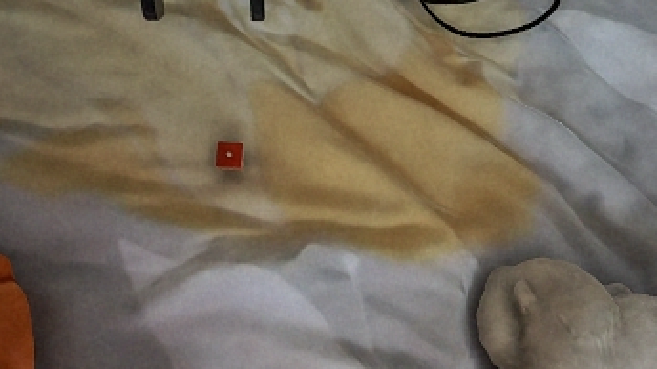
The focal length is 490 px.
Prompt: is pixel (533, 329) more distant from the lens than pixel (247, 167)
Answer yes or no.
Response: no

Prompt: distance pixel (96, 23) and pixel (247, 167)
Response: 0.138 m

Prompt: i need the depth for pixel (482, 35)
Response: 0.387 m

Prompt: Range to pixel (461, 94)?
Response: 0.345 m

